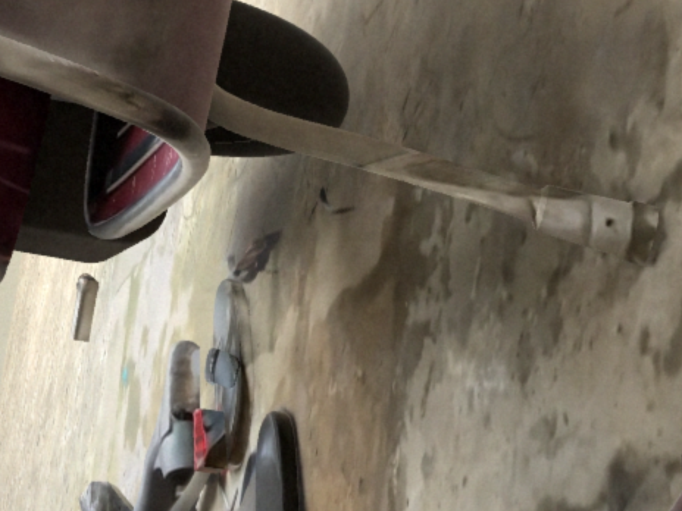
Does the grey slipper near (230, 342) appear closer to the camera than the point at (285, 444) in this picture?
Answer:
no
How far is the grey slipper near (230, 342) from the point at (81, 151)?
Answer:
about 65.3 cm
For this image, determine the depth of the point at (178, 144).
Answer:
about 54.3 cm
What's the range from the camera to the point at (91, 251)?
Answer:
about 126.2 cm
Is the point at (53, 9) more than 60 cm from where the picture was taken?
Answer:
no
